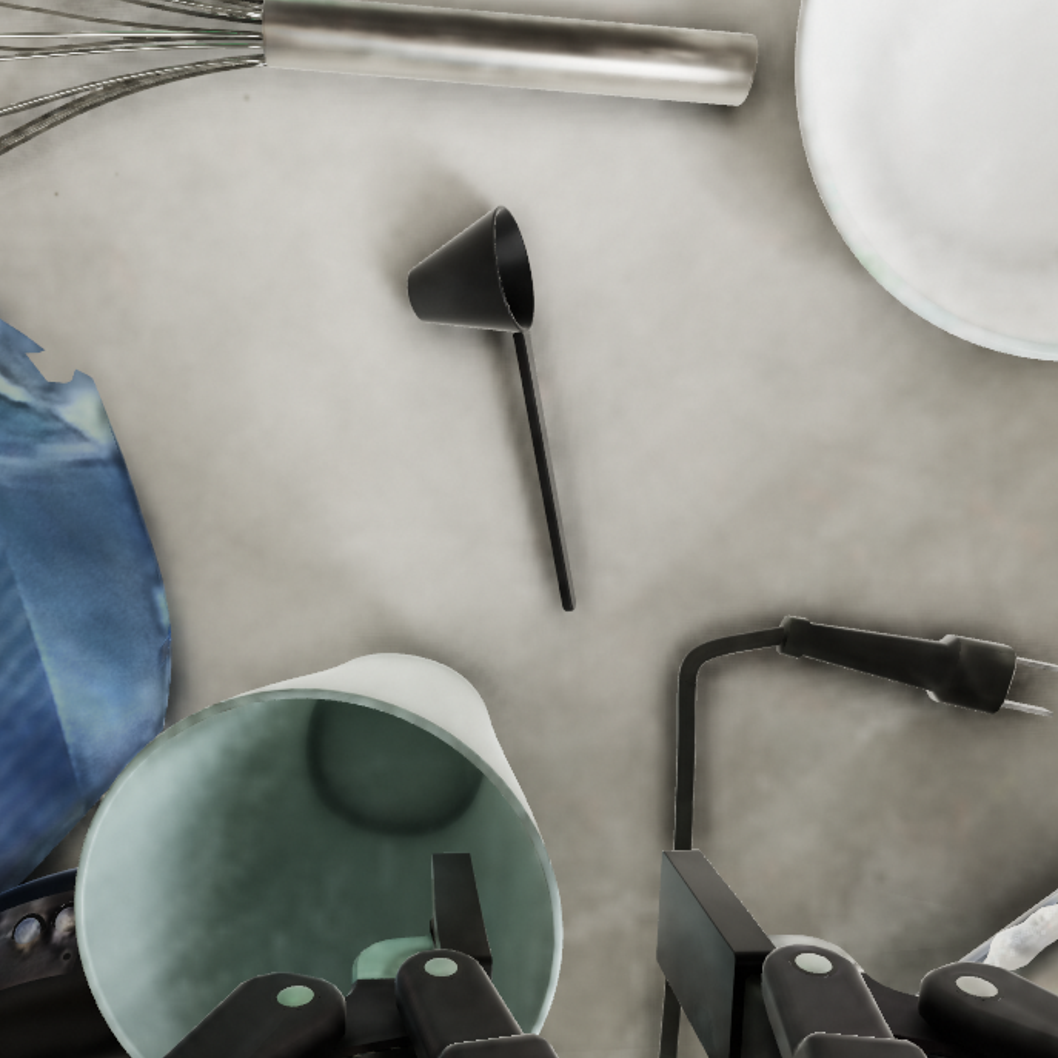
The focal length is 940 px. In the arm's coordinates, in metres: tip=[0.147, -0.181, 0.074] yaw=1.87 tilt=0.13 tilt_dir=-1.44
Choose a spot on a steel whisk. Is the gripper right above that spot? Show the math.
Steel whisk: pixel (431, 30)
Going straight down, the gripper lands at: (542, 731)
Error right in the picture ≈ -0.033 m
Error up in the picture ≈ 0.185 m
Picture right, in the arm's axes = (cos(yaw), sin(yaw)) = (cos(1.87), sin(1.87)) = (-0.295, 0.956)
Picture up, in the arm's axes = (-sin(yaw), cos(yaw)) = (-0.956, -0.295)
Move = error right * picture right + error up * picture up = -0.033 * (-0.295, 0.956) + 0.185 * (-0.956, -0.295) = (-0.167, -0.086) m
Target = tip + move = (0.147, -0.181) + (-0.167, -0.086) = (-0.020, -0.267) m
Distance to move = sqrt((-0.167)^2 + (-0.086)^2) = 0.188 m
Lined up (within 0.02 m)? 0.188 >= 0.02, so no
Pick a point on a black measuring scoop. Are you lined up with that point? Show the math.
Black measuring scoop: pixel (473, 271)
Going straight down, the gripper lands at: (542, 731)
Error right in the picture ≈ -0.021 m
Error up in the picture ≈ 0.128 m
Picture right, in the arm's axes = (cos(yaw), sin(yaw)) = (cos(1.87), sin(1.87)) = (-0.295, 0.956)
Picture up, in the arm's axes = (-sin(yaw), cos(yaw)) = (-0.956, -0.295)
Move = error right * picture right + error up * picture up = -0.021 * (-0.295, 0.956) + 0.128 * (-0.956, -0.295) = (-0.116, -0.058) m
Target = tip + move = (0.147, -0.181) + (-0.116, -0.058) = (0.031, -0.239) m
Distance to move = sqrt((-0.116)^2 + (-0.058)^2) = 0.130 m
Lined up (within 0.02 m)? 0.130 >= 0.02, so no
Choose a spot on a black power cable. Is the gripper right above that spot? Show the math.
Black power cable: pixel (923, 667)
Going straight down, the gripper lands at: (542, 731)
Error right in the picture ≈ 0.104 m
Error up in the picture ≈ 0.024 m
Picture right, in the arm's axes = (cos(yaw), sin(yaw)) = (cos(1.87), sin(1.87)) = (-0.295, 0.956)
Picture up, in the arm's axes = (-sin(yaw), cos(yaw)) = (-0.956, -0.295)
Move = error right * picture right + error up * picture up = 0.104 * (-0.295, 0.956) + 0.024 * (-0.956, -0.295) = (-0.054, 0.092) m
Target = tip + move = (0.147, -0.181) + (-0.054, 0.092) = (0.093, -0.089) m
Distance to move = sqrt((-0.054)^2 + 0.092^2) = 0.107 m
Lined up (within 0.02 m)? 0.107 >= 0.02, so no
